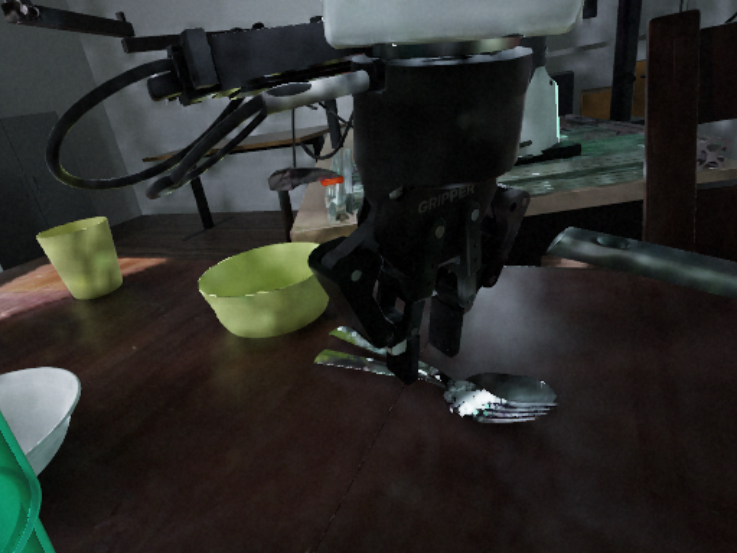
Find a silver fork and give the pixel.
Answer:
(468,405)

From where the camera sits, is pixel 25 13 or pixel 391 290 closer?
pixel 391 290

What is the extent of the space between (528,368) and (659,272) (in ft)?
0.389

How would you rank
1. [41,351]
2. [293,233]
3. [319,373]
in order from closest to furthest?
[319,373] < [41,351] < [293,233]

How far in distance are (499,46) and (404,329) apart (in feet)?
0.438

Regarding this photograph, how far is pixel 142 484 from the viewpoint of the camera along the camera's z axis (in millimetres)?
234

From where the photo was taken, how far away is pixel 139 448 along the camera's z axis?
0.261m

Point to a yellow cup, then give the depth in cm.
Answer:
(82, 246), 48.1 cm

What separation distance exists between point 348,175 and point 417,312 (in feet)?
1.645

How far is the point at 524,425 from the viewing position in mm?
239

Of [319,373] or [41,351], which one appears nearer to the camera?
[319,373]

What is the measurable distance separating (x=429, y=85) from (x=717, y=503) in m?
0.202

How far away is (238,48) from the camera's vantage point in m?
0.198

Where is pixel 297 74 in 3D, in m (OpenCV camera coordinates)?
(-0.035, -0.100, 0.217)

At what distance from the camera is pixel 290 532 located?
0.197 metres

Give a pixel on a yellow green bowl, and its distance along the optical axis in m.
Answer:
(250, 315), 0.342 m

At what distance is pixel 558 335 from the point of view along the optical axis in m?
0.310

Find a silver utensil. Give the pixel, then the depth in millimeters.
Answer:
(517, 387), 252 millimeters

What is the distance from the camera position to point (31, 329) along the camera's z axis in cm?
45.4

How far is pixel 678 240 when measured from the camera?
38.2 cm

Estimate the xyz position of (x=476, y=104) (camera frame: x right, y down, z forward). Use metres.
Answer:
(0.040, -0.063, 0.165)
